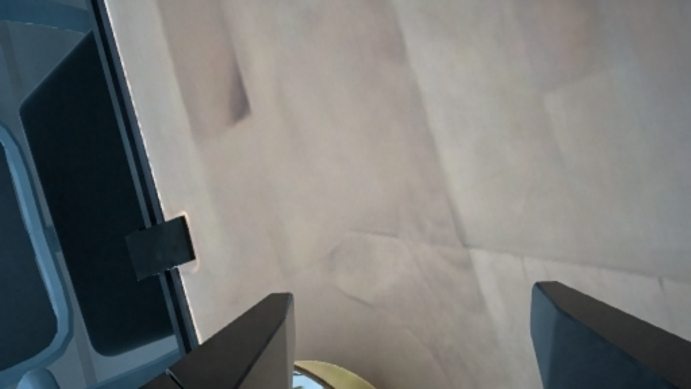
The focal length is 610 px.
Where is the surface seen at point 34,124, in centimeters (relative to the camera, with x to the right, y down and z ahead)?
(-54.9, -12.3, 108.5)

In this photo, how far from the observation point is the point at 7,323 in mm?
986

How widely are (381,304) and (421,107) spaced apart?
90 mm

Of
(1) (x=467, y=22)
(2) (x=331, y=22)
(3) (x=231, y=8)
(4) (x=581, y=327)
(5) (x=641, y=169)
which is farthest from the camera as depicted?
(3) (x=231, y=8)

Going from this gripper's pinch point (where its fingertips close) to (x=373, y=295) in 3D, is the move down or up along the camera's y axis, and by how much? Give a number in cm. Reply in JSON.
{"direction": "down", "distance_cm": 2.3}

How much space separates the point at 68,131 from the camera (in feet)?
3.36

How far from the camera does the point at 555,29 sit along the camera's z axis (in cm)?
21.8

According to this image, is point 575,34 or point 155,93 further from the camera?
point 155,93

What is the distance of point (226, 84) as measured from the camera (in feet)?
1.04

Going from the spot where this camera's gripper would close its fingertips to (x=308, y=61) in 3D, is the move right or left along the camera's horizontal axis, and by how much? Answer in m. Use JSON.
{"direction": "left", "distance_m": 0.029}

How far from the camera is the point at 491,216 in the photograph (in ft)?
0.79

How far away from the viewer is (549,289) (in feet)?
0.34

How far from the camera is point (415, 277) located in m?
0.26

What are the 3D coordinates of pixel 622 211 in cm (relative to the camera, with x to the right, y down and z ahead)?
(9.6, 0.6, 21.2)

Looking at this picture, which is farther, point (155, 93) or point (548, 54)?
point (155, 93)

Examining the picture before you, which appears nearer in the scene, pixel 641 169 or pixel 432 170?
pixel 641 169

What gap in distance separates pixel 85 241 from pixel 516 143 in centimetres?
95.3

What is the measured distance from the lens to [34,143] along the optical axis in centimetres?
109.3

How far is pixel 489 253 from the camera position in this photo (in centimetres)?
24.3

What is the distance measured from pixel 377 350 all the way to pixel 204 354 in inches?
8.15

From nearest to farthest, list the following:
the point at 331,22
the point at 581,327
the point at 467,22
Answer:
1. the point at 581,327
2. the point at 467,22
3. the point at 331,22

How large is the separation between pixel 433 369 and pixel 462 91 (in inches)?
4.64

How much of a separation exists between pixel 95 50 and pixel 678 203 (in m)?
0.92

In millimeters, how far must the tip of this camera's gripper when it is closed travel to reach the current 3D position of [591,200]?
131

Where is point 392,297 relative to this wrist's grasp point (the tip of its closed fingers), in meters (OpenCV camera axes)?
(0.009, 0.024, 0.160)

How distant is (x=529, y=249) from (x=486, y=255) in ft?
0.06

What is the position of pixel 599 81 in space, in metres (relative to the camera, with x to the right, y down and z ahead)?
(0.087, -0.039, 0.211)
